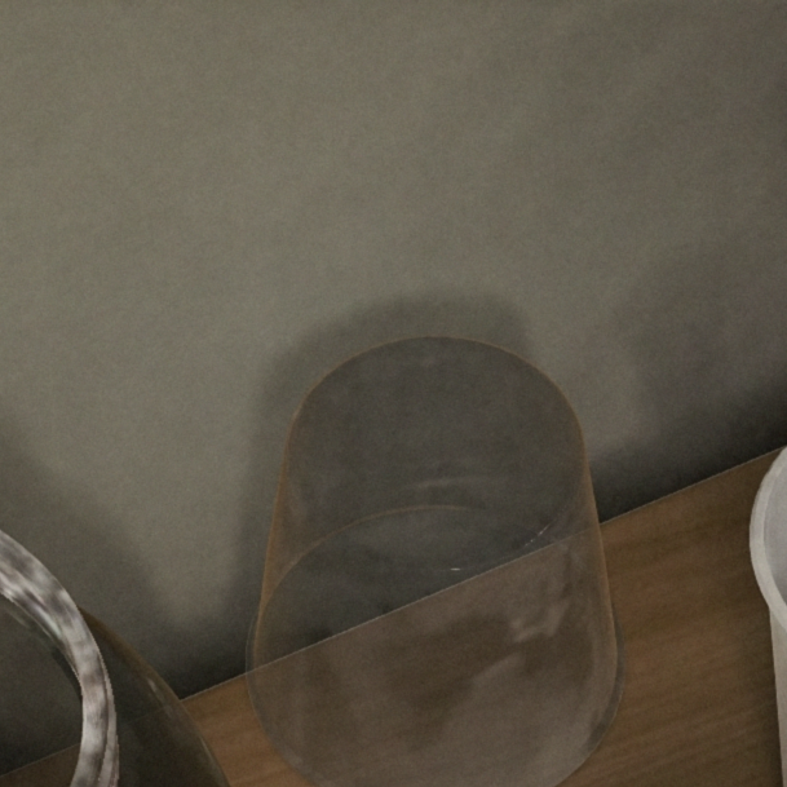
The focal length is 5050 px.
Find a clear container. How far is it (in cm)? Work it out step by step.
Pixel: (445, 474)
Endpoints: (267, 546), (617, 613)
Size in pixels = √((617 − 267)² + (613 − 546)²) = 356 px
Actual size ≈ 8.4 cm
Distance from the camera = focal length × actual size ÷ size in pixels = 5050 × 8.4 ÷ 356 = 119.2 cm
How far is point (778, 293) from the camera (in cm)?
121.6
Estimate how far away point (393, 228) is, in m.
1.125
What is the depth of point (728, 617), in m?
1.176
